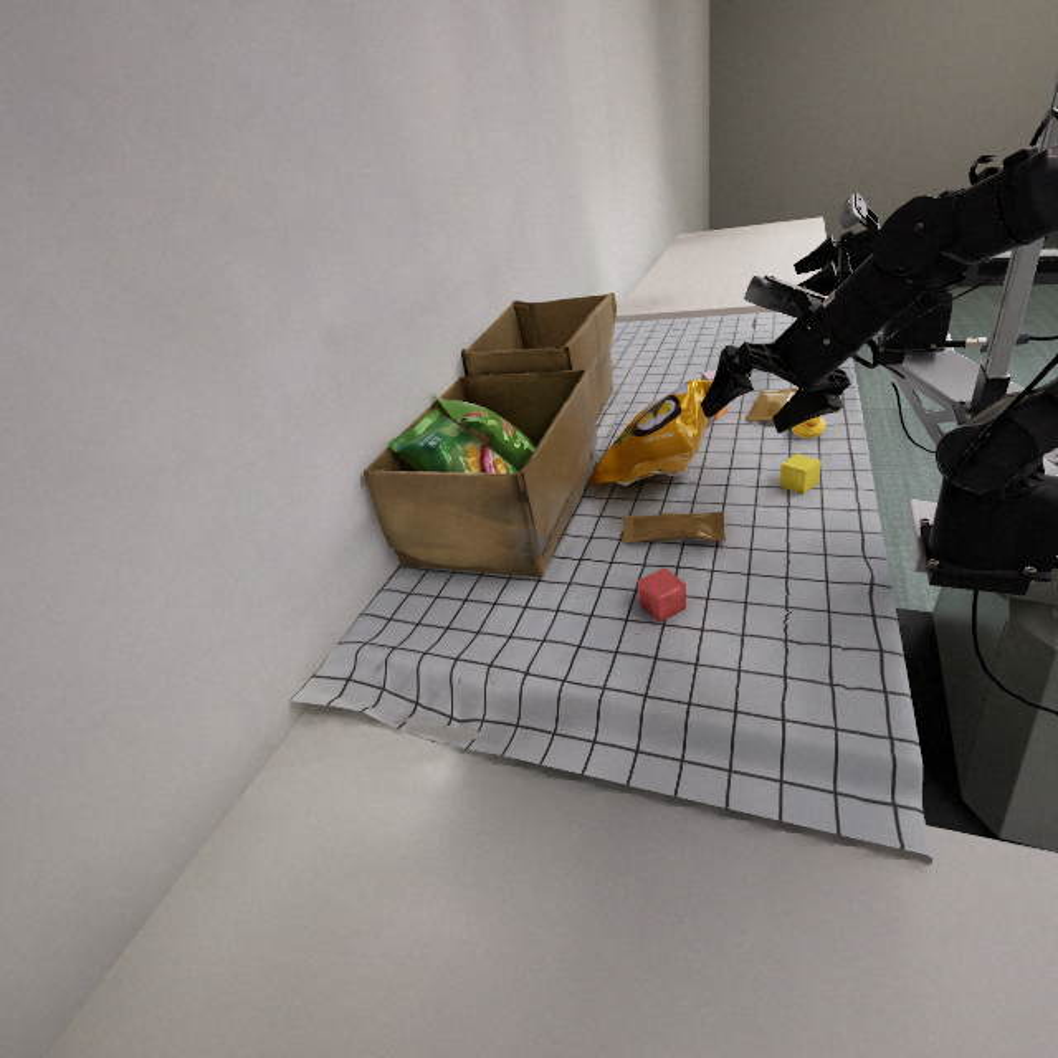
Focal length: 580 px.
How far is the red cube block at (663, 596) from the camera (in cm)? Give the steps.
Real size ~ 4.8 cm
Endpoints: (652, 573), (672, 614)
Apparent size = sqrt((672 - 652)**2 + (614 - 573)**2) = 46 px
Distance = focal length * real size / apparent size = 580 * 4.8 / 46 = 60.5 cm
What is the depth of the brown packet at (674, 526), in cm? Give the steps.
Real size ~ 12.3 cm
Endpoints: (623, 528), (723, 525)
Apparent size = sqrt((723 - 623)**2 + (528 - 525)**2) = 100 px
Distance = focal length * real size / apparent size = 580 * 12.3 / 100 = 71.3 cm
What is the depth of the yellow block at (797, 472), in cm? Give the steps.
Real size ~ 5.1 cm
Endpoints: (780, 467), (818, 479)
Apparent size = sqrt((818 - 780)**2 + (479 - 467)**2) = 40 px
Distance = focal length * real size / apparent size = 580 * 5.1 / 40 = 74.0 cm
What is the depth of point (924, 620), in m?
1.251
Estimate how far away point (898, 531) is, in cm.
183.9
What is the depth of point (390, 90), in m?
0.723
